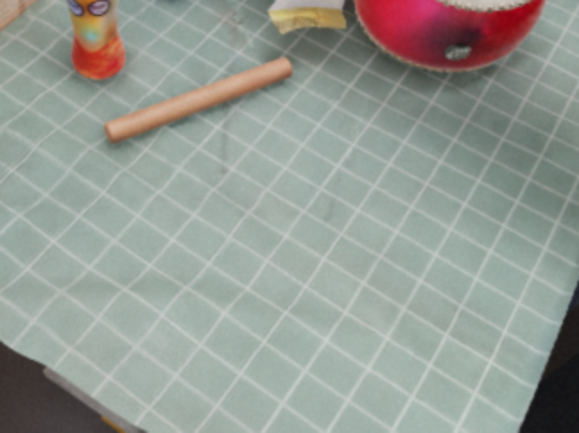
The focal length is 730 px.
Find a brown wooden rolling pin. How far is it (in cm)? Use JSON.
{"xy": [117, 131], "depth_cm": 81.5}
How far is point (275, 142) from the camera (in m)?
0.850
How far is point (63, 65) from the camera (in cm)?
89.3
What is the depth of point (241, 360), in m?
0.697
